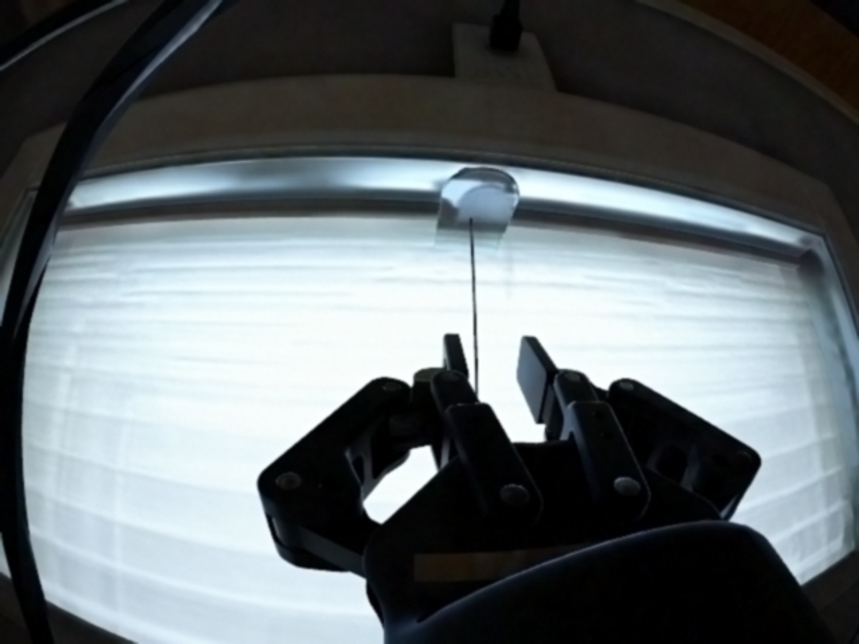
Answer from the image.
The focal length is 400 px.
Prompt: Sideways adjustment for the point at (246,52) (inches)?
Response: left 7.1

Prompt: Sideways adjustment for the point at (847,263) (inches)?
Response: right 14.1

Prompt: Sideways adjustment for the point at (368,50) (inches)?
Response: left 2.8

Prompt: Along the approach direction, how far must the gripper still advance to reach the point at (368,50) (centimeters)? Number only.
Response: 18.2

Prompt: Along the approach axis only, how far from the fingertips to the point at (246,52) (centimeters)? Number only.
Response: 18.6

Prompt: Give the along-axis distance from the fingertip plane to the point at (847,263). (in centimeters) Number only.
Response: 5.8

